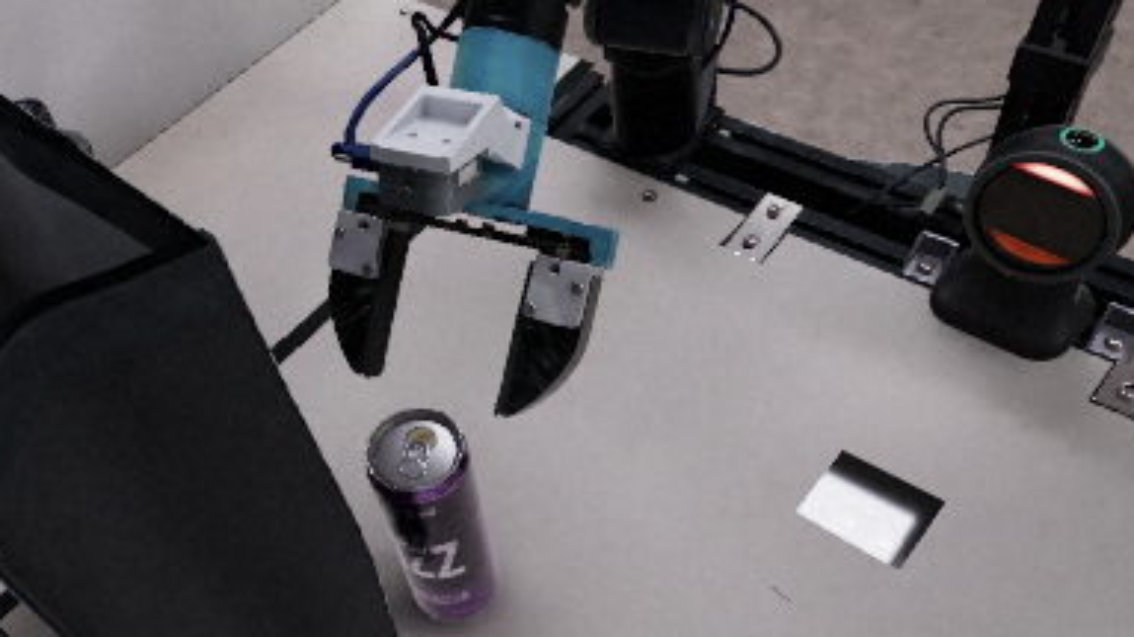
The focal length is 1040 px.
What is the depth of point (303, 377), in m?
0.80
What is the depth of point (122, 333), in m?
0.32
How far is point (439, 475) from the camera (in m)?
0.55
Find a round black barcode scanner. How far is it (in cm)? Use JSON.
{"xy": [1082, 179], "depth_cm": 62.6}
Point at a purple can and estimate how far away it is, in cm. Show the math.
Location: (430, 460)
Edges: (388, 532), (479, 497)
Span in pixels = √((479 - 388)² + (532 - 497)²) = 97 px
Physical span ≈ 5.4 cm
Depth = focal length × physical span / span in pixels = 1040 × 5.4 / 97 = 57.9 cm
